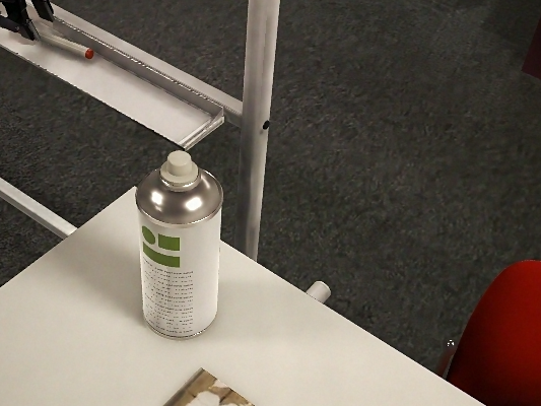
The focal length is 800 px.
> Okay, the spray can seen at (186, 300) versus the spot at (230, 51): which one's closer to the camera?
the spray can seen at (186, 300)
> How far away does the spot at (182, 287) sit from the point where this was shot? I need it in m.
about 0.63 meters
> Is the gap between the camera and the white marker seen at (74, 48) smaller than 1.4 meters?
yep
> I want to know how far the spot at (220, 160) is from the camera. I need it in m.
about 1.93 meters
